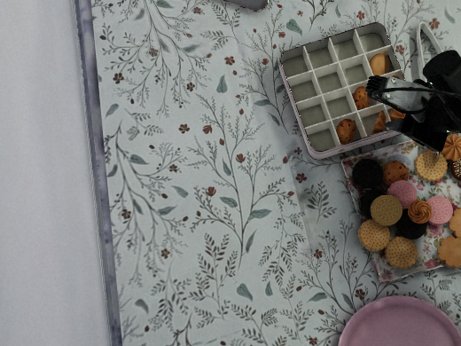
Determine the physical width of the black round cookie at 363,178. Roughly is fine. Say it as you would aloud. five centimetres
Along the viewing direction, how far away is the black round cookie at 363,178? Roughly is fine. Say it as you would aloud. one hundred eighty-one centimetres
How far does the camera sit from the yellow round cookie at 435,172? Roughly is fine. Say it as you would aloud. one hundred eighty centimetres
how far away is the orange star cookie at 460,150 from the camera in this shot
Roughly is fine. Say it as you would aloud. one hundred eighty centimetres
